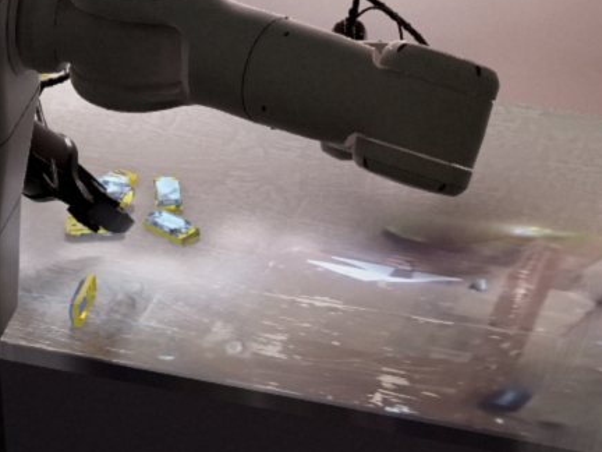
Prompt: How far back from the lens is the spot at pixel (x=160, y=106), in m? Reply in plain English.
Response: I'd estimate 3.15 m.

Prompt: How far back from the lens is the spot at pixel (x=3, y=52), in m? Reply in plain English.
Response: I'd estimate 3.15 m.

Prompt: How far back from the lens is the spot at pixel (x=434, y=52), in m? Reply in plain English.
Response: I'd estimate 3.01 m.

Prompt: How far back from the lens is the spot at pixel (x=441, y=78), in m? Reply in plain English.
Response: I'd estimate 3.00 m.

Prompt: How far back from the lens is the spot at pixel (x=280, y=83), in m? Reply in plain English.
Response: I'd estimate 3.05 m.

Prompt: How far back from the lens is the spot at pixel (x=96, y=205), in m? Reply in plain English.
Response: I'd estimate 3.71 m.

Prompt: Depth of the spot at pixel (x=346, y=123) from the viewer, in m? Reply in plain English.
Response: About 3.03 m from the camera.

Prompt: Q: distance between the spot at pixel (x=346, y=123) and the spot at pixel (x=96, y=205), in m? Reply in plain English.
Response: They're about 0.72 m apart.

